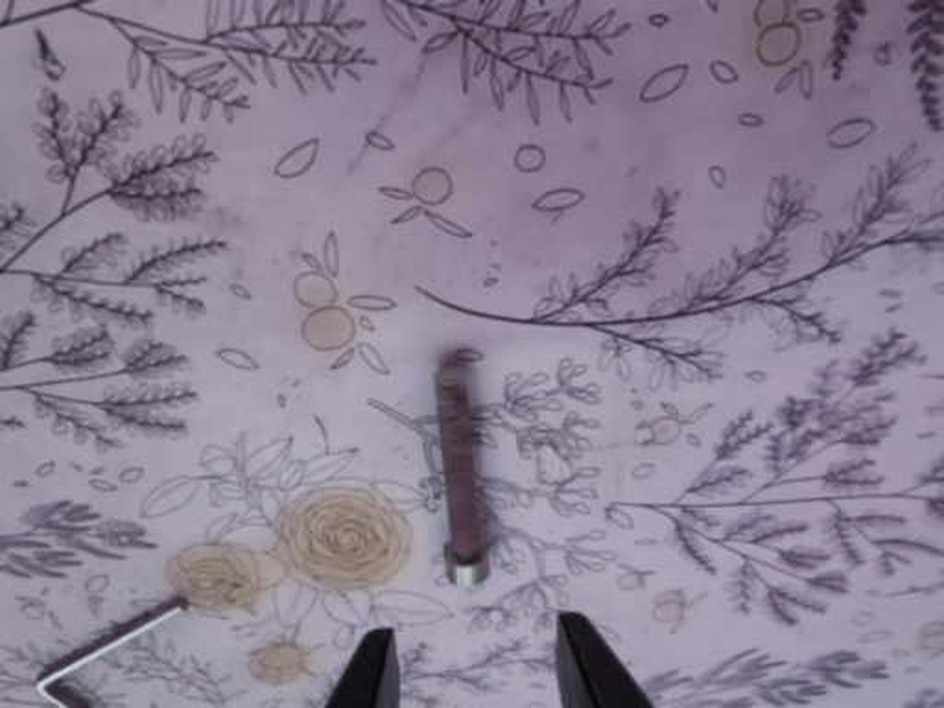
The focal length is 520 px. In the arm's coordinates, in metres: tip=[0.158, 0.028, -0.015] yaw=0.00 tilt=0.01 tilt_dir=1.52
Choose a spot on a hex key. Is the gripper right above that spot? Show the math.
Hex key: pixel (89, 653)
Going straight down, the gripper lands at: (465, 485)
Error right in the picture: about -0.117 m
Error up in the picture: about -0.057 m
Picture right, in the arm's axes = (cos(yaw), sin(yaw)) = (cos(0.00), sin(0.00)) = (1.000, 0.000)
Picture up, in the arm's axes = (-sin(yaw), cos(yaw)) = (0.000, 1.000)
Move = error right * picture right + error up * picture up = -0.117 * (1.000, 0.000) + (-0.057) * (0.000, 1.000) = (-0.117, -0.057) m
New position = tip + move = (0.158, 0.028) + (-0.117, -0.057) = (0.041, -0.029) m
Length of the move = sqrt((-0.117)^2 + (-0.057)^2) = 0.130 m
Lined up (within 0.02 m)? 0.130 >= 0.02, so no
